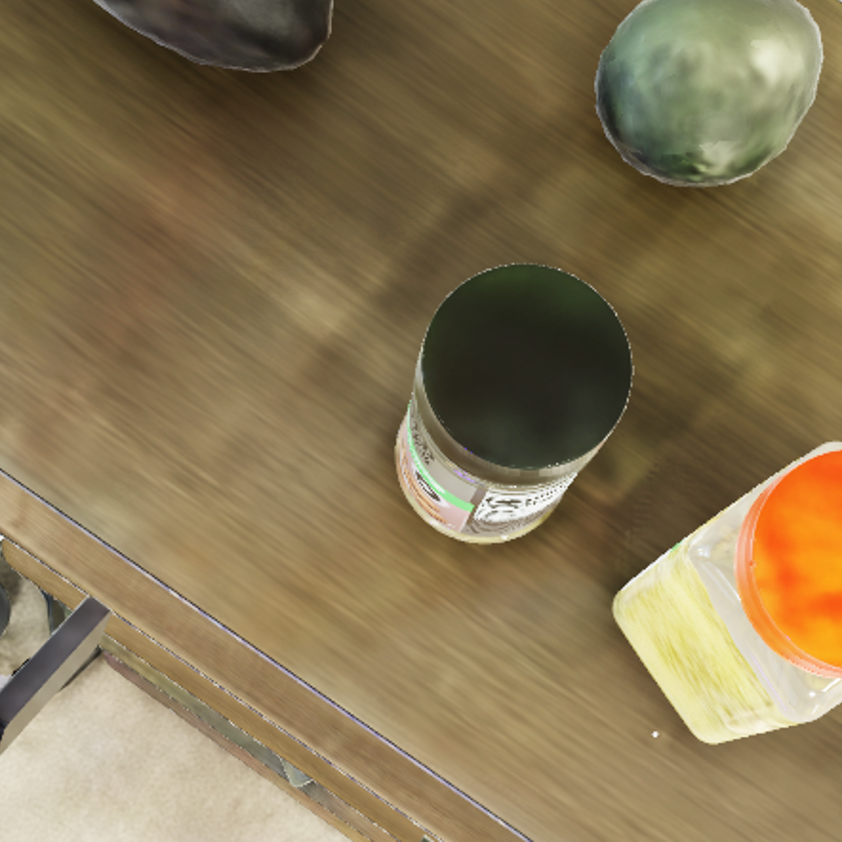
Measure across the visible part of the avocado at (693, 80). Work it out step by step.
True size ≈ 7.0 cm
Edge pixels: (598, 70), (815, 95)
Apparent size = √((815 − 598)² + (95 − 70)²) = 218 px
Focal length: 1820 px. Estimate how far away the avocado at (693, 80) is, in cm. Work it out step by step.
Distance from the camera = focal length × true size / apparent size = 1820 × 7.0 / 218 = 58.4 cm
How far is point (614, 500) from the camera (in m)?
0.578
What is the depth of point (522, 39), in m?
0.612
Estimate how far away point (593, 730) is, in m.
0.560
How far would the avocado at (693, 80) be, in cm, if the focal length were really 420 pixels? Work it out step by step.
Distance from the camera = focal length × true size / apparent size = 420 × 7.0 / 218 = 13.5 cm
